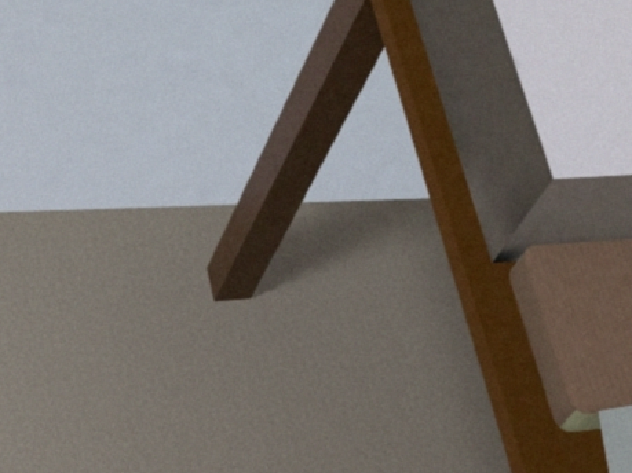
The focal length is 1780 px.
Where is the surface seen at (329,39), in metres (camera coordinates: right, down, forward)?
(0.015, -0.211, 1.895)

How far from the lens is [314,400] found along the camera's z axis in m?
2.296

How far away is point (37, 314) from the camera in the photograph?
2.247 m

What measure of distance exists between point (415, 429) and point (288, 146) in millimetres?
480

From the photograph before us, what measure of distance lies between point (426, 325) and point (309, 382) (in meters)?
0.197

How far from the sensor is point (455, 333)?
7.905ft

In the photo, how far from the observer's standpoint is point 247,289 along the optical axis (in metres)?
2.319

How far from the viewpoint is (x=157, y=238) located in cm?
235.3

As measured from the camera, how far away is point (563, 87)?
1.499 meters

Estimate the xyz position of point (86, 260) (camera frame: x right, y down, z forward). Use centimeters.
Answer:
(-29.5, 3.1, 230.6)

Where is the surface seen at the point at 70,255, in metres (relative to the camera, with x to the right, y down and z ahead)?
(-0.314, 0.023, 2.304)

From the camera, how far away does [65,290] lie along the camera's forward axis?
2.275 meters

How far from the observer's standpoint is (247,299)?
234.4cm

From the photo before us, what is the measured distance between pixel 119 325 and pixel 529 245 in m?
0.853

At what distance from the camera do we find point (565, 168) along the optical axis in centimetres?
145.4
